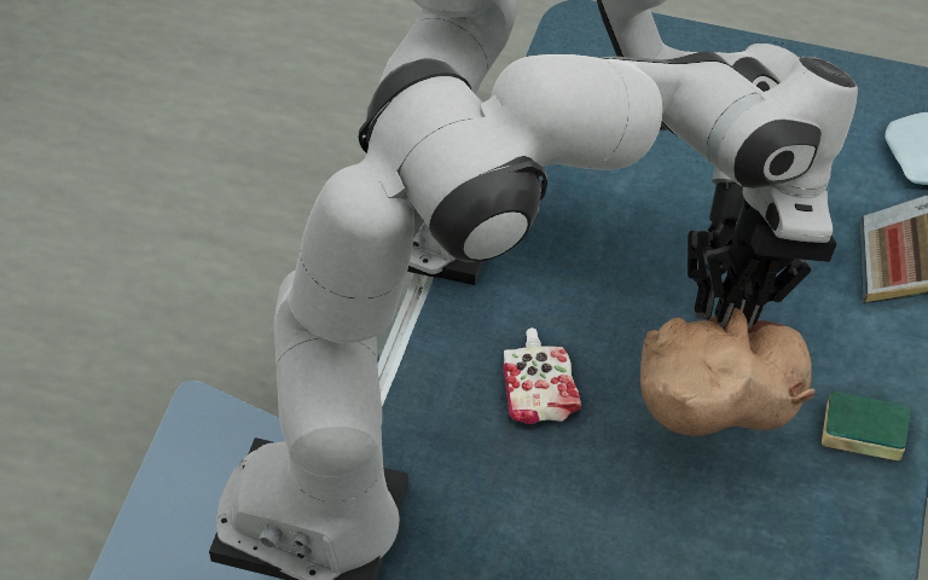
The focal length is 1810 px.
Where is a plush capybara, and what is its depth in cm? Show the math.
Location: (734, 358)
Opposite edges: (640, 378), (810, 364)
Size in pixels = √((810 − 640)² + (378 − 364)²) = 171 px
True size ≈ 20.7 cm
Depth = focal length × true size / size in pixels = 1810 × 20.7 / 171 = 219.1 cm
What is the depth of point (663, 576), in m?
2.209
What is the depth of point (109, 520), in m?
3.103
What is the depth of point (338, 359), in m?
1.906
